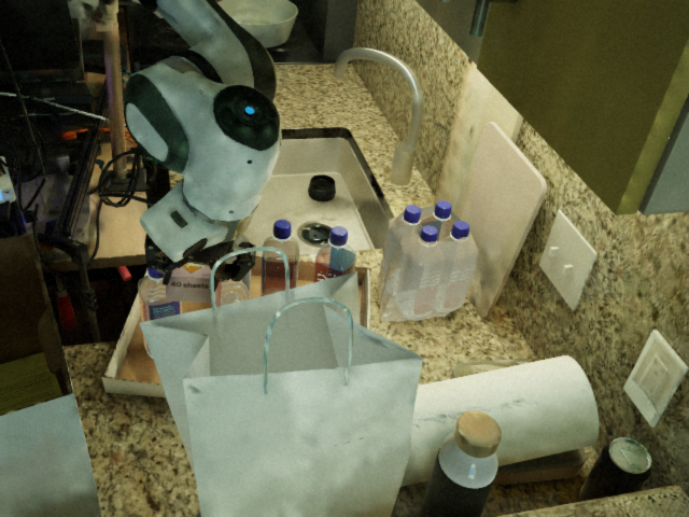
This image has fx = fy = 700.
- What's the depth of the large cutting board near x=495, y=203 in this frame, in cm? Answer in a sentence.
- The depth of the large cutting board near x=495, y=203 is 125 centimetres.
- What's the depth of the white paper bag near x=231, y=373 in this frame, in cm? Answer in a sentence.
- The depth of the white paper bag near x=231, y=373 is 78 centimetres.
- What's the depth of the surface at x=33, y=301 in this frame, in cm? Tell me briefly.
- The depth of the surface at x=33, y=301 is 101 centimetres.
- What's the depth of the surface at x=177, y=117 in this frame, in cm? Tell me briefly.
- The depth of the surface at x=177, y=117 is 70 centimetres.
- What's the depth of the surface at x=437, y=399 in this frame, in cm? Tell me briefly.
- The depth of the surface at x=437, y=399 is 94 centimetres.
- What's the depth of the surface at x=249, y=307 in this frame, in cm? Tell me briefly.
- The depth of the surface at x=249, y=307 is 72 centimetres.
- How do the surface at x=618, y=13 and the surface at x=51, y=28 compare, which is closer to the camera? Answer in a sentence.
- Looking at the surface at x=618, y=13 and the surface at x=51, y=28, what sits nearer the lens is the surface at x=618, y=13.
